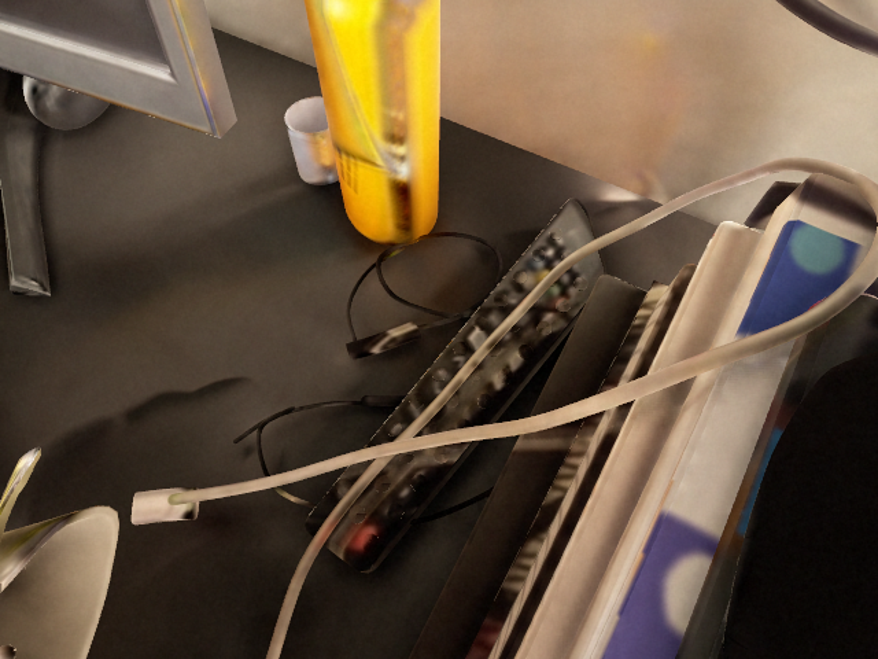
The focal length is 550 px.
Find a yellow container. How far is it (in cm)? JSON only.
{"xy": [380, 146], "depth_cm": 20.2}
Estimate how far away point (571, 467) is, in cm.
17.0
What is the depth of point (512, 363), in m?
0.210
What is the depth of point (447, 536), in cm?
20.8
